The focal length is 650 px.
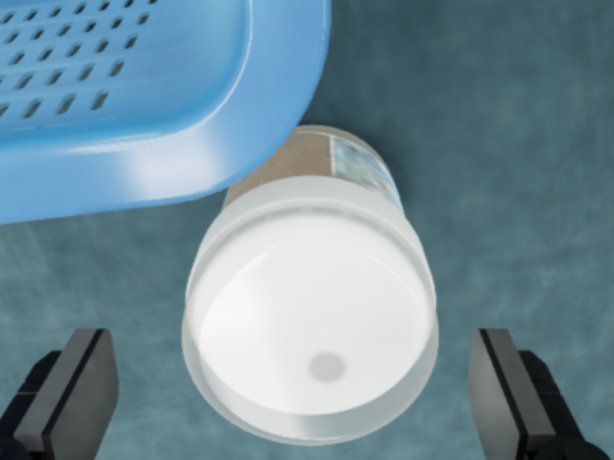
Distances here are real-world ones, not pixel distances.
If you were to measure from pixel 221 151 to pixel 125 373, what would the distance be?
0.184 metres

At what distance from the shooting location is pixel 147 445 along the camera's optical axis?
0.304m

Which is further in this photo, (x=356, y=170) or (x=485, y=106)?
(x=485, y=106)

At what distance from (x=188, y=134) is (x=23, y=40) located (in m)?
0.086

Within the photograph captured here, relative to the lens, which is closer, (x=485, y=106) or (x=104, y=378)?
(x=104, y=378)

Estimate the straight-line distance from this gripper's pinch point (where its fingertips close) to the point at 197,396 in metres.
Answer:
0.144

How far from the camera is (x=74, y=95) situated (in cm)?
15.1

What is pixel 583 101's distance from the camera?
23.2 centimetres

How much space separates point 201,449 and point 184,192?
0.664ft

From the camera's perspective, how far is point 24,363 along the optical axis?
0.284 m

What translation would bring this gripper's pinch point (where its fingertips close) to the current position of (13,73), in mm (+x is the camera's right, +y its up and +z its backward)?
(-71, 68, -3)

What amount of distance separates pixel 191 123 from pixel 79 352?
0.056m

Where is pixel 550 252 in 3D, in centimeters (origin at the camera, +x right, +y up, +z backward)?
(9.7, -0.9, -25.8)

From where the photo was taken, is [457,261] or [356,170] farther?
[457,261]

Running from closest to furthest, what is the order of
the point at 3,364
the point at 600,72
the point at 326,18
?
the point at 326,18, the point at 600,72, the point at 3,364

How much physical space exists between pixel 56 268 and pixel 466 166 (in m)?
0.166

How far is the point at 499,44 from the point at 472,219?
6.6cm

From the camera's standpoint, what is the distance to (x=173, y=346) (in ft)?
0.918

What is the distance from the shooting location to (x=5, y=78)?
164mm

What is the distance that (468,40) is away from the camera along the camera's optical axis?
0.224m

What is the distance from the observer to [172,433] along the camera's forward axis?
0.300 metres

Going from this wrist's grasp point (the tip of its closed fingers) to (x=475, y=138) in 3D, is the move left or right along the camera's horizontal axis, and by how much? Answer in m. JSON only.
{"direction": "right", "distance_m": 0.065}

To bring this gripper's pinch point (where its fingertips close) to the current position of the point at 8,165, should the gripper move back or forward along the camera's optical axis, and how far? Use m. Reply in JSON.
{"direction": "back", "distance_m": 0.028}

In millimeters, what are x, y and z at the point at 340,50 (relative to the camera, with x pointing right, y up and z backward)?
(12, 62, -226)

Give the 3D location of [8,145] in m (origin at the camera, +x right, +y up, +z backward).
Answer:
(-0.061, 0.017, -0.134)

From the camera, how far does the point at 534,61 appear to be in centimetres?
22.6

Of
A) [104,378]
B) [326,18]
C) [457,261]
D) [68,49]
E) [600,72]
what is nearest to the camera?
[326,18]
